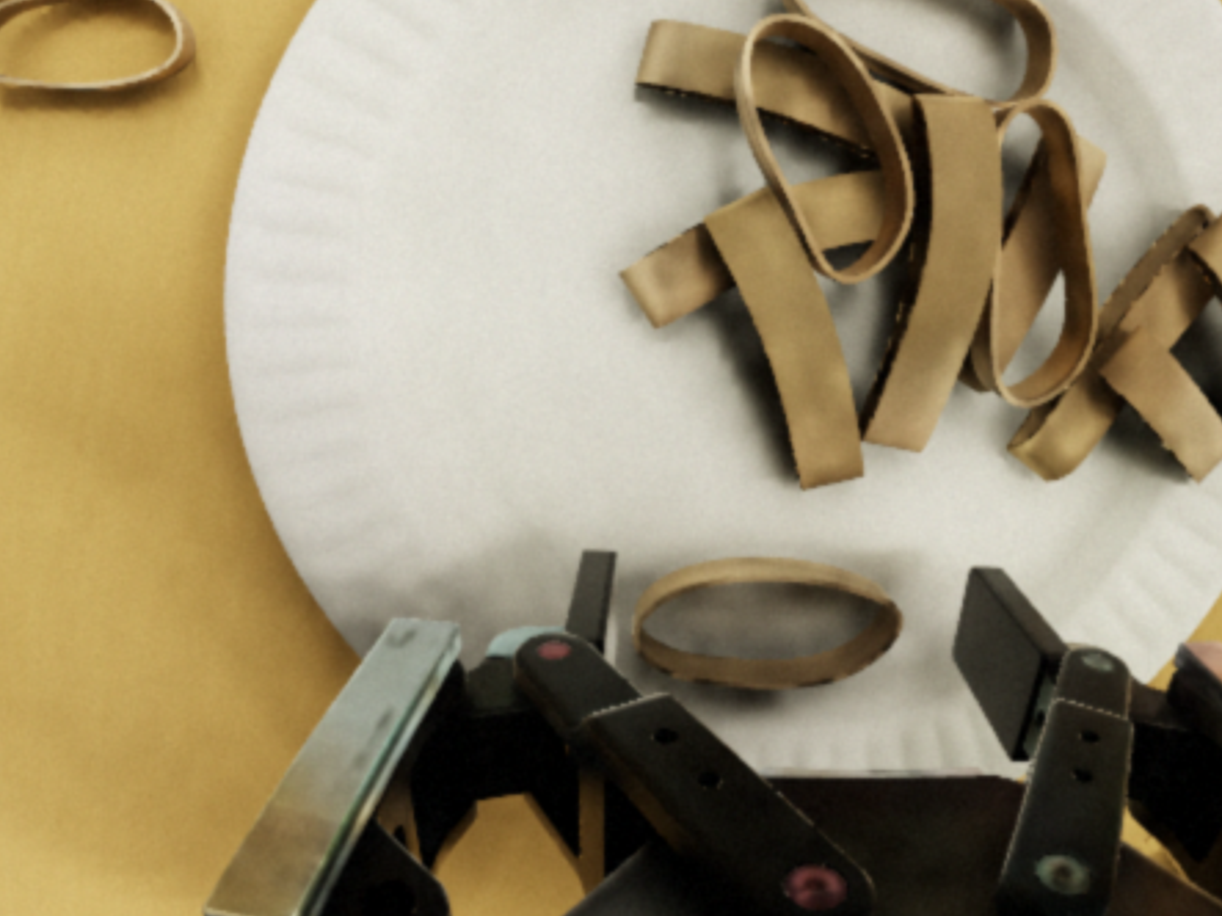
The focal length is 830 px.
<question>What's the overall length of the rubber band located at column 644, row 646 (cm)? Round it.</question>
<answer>Approximately 6 cm.</answer>
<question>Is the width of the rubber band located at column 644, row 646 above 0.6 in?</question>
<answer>yes</answer>
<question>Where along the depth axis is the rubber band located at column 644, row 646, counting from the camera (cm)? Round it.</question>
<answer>Estimated at 17 cm.</answer>
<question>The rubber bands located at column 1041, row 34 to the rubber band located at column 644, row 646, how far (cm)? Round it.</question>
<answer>Best guess: 15 cm.</answer>
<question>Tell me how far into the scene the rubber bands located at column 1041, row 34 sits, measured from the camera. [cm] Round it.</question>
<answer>That's 12 cm.</answer>
